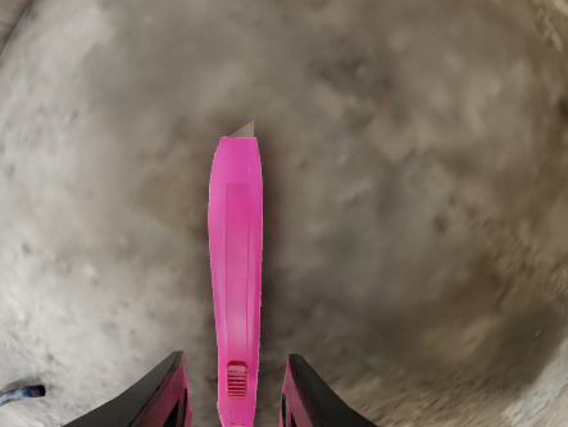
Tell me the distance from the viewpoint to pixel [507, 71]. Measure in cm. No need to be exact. 9 cm.
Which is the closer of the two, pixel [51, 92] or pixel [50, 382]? Pixel [51, 92].
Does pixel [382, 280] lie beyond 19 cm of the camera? No.
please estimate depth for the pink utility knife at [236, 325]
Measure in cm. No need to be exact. 10 cm.
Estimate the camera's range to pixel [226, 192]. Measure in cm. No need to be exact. 8 cm.
